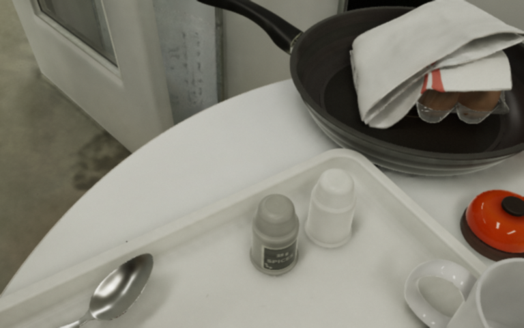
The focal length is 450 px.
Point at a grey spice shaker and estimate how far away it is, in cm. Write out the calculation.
Pixel: (284, 225)
Edge pixels: (251, 234), (298, 235)
Apparent size = √((298 - 251)² + (235 - 234)²) = 47 px
Actual size ≈ 3.8 cm
Distance from the camera = focal length × actual size / apparent size = 450 × 3.8 / 47 = 36.4 cm
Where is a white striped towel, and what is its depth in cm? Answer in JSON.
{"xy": [471, 42], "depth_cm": 49.4}
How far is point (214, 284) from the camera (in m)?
0.386
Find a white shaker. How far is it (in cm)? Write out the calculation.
Pixel: (337, 201)
Edge pixels: (309, 204), (354, 211)
Apparent size = √((354 - 309)² + (211 - 204)²) = 46 px
Actual size ≈ 3.9 cm
Distance from the camera = focal length × actual size / apparent size = 450 × 3.9 / 46 = 38.2 cm
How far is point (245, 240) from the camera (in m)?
0.418
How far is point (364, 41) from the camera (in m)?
0.594
